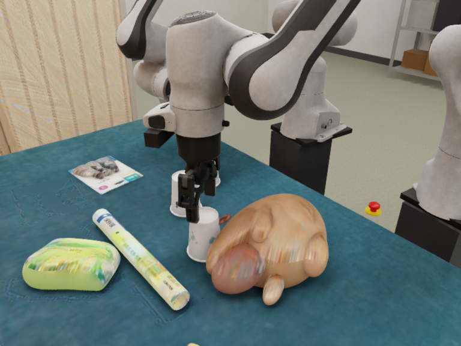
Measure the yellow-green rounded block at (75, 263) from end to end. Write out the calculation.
True span ≈ 15.8 cm
Opposite edges: (24, 262), (118, 265)
Apparent span = √((118 − 24)² + (265 − 262)²) = 94 px
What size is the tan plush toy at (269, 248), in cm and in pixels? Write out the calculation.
True span ≈ 23.6 cm
Opposite edges: (213, 284), (321, 216)
Apparent span = √((321 − 213)² + (284 − 216)²) = 128 px
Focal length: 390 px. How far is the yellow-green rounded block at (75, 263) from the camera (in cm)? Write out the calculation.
Depth = focal length × true span / apparent span = 390 × 15.8 / 94 = 65.6 cm
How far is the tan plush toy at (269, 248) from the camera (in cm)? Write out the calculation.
Depth = focal length × true span / apparent span = 390 × 23.6 / 128 = 71.9 cm
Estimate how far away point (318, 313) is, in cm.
65.0
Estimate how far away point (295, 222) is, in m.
0.707
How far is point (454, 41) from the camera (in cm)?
76.7
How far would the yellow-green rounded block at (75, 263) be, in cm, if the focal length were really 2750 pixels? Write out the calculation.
Depth = focal length × true span / apparent span = 2750 × 15.8 / 94 = 462.2 cm
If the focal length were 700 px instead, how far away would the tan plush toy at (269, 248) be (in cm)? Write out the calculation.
Depth = focal length × true span / apparent span = 700 × 23.6 / 128 = 129.1 cm
